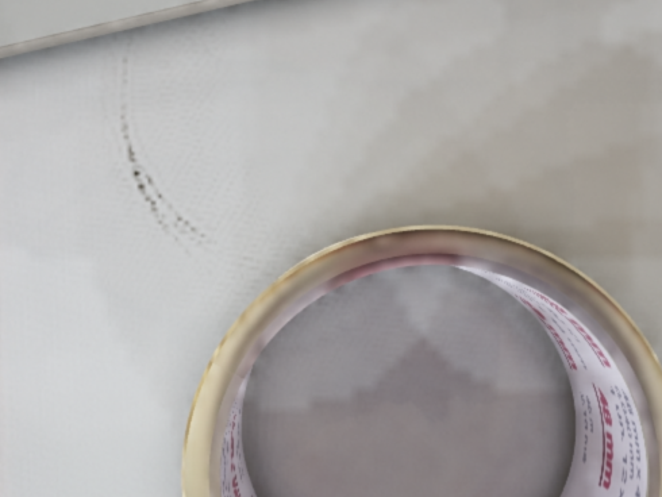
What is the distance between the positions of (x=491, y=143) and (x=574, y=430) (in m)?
0.069

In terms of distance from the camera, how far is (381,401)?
214 millimetres

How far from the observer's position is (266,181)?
0.212 metres

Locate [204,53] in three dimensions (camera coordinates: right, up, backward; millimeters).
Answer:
(-29, 45, -211)

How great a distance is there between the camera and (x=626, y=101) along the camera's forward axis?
0.705 feet

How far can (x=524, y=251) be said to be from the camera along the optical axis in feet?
0.546

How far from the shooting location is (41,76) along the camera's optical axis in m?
0.210

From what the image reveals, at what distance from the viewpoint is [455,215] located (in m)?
0.214

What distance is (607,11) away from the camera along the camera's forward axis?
0.214 m

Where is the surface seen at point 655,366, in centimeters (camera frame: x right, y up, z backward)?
(5.8, -2.1, -16.7)

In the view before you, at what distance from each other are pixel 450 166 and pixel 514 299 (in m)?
0.034

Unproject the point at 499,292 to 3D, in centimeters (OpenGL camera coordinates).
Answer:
(3.9, -1.0, -21.5)

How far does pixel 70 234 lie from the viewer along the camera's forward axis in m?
0.211

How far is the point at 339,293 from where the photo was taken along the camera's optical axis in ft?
0.700
